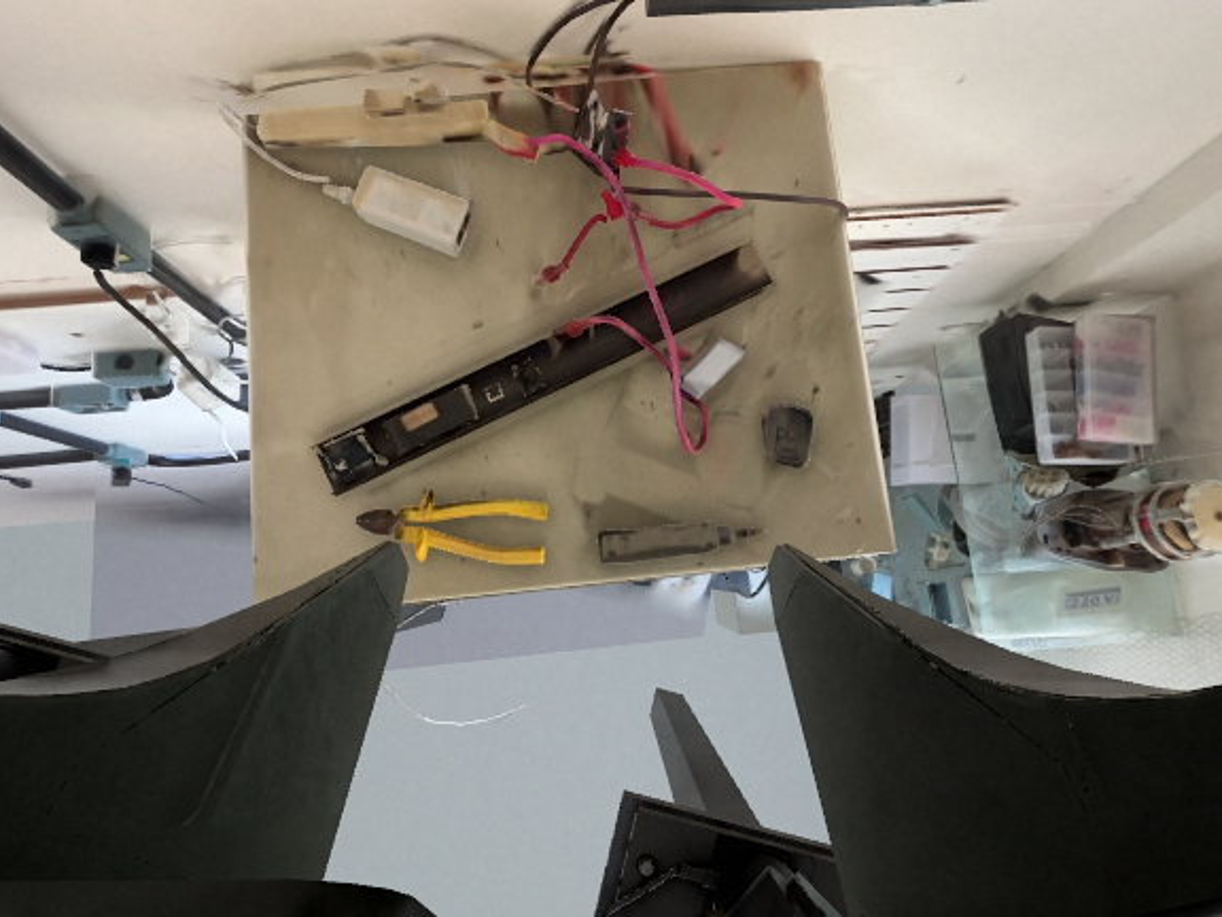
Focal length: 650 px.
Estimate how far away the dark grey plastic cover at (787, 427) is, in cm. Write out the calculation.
Actual size ≈ 5.8 cm
Opposite edges: (787, 401), (787, 466)
Size in pixels = 466 - 401 = 65 px
Distance = focal length × actual size / size in pixels = 650 × 5.8 / 65 = 58.0 cm
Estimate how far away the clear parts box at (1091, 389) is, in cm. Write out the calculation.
Actual size ≈ 24.3 cm
Opposite edges: (1091, 314), (1091, 464)
Size in pixels = 464 - 314 = 150 px
Distance = focal length × actual size / size in pixels = 650 × 24.3 / 150 = 105.3 cm
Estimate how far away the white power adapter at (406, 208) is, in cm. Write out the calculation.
Actual size ≈ 12.0 cm
Opposite edges: (341, 186), (468, 230)
Size in pixels = √((468 - 341)² + (230 - 186)²) = 134 px
Distance = focal length × actual size / size in pixels = 650 × 12.0 / 134 = 58.2 cm
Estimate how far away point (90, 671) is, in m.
0.074
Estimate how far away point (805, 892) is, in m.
0.394
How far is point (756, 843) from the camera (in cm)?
50.5
